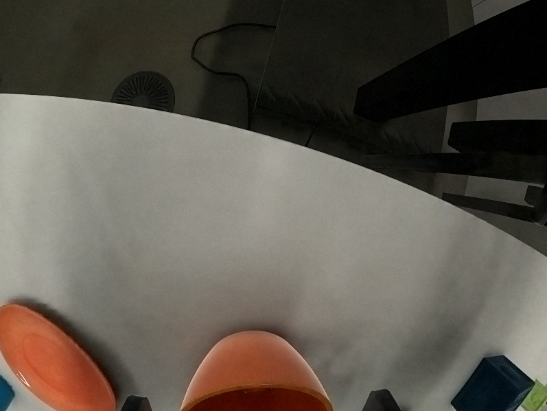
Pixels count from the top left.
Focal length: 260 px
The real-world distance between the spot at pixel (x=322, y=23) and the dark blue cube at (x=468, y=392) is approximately 0.72 m.
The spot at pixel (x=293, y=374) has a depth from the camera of 0.07 m.
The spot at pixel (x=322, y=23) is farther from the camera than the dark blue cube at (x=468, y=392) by 0.38 m.
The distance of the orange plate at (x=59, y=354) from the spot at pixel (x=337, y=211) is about 0.17 m.
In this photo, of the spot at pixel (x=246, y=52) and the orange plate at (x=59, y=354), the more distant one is the spot at pixel (x=246, y=52).
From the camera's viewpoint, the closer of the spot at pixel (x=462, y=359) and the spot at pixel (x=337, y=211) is the spot at pixel (x=337, y=211).
